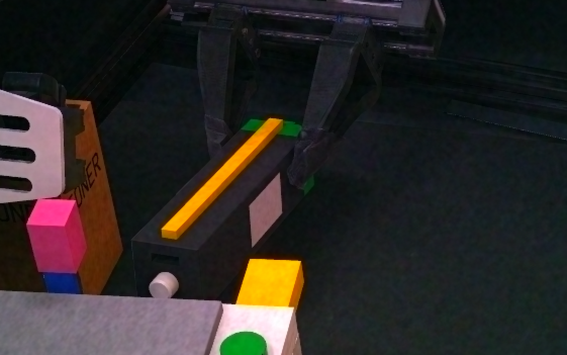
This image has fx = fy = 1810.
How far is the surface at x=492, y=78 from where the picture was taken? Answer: 110.0 cm
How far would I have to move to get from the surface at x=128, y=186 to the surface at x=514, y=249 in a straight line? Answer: 24.0 cm
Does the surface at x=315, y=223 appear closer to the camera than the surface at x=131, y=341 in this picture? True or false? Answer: False
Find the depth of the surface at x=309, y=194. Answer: 106.1 cm
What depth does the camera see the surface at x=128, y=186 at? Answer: 108.7 cm
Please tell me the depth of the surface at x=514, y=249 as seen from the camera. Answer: 100.2 cm
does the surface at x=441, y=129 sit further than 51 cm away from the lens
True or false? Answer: True
